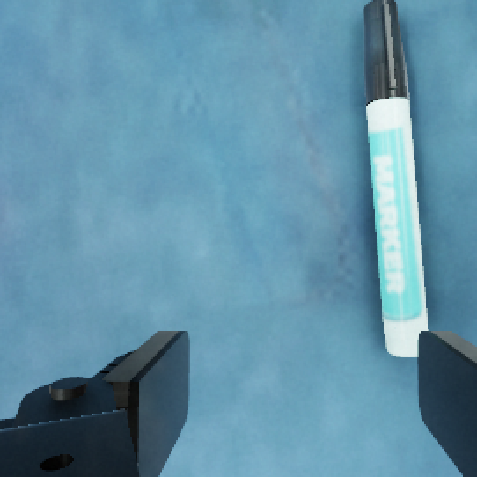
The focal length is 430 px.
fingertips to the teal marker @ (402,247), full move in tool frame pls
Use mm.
41 to the right; 28 up; 61 forward
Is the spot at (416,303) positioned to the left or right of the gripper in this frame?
right
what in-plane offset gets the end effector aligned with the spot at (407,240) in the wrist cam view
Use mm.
43 to the right; 30 up
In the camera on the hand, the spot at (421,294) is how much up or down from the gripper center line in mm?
9 up
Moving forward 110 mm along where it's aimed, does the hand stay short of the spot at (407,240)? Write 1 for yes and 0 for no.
0
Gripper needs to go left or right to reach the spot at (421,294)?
right
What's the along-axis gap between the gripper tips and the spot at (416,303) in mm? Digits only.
61
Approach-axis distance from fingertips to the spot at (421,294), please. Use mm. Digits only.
63
